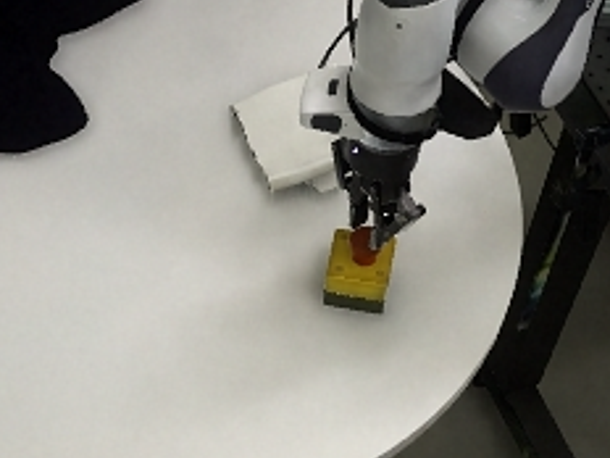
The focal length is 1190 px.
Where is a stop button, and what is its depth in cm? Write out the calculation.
Location: (366, 272)
Edges: (329, 262), (388, 273)
Size in the image = √((388 − 329)² + (273 − 262)²) = 60 px
True size ≈ 6.9 cm
Distance from the camera = focal length × true size ÷ size in the image = 1190 × 6.9 ÷ 60 = 136.8 cm
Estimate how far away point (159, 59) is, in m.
1.585
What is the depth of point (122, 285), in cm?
138.8
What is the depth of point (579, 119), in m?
1.473
